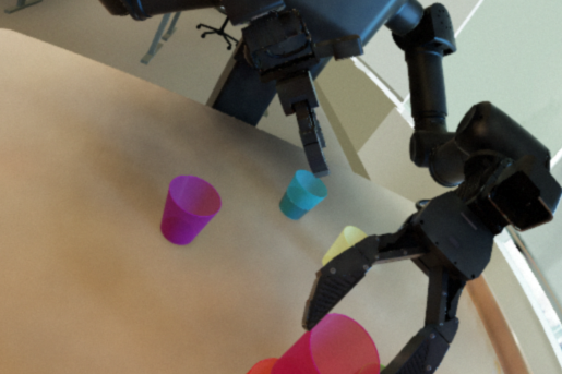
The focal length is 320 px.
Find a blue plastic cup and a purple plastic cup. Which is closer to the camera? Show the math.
Blue plastic cup: at (309, 194), depth ≈ 59.3 cm
Purple plastic cup: at (198, 210), depth ≈ 47.6 cm
Depths: 47.6 < 59.3
Closer: purple plastic cup
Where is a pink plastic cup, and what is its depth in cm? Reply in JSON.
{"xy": [311, 359], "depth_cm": 21.3}
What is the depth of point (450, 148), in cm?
44.5
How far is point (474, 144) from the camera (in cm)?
33.6
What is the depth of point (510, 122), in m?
0.315
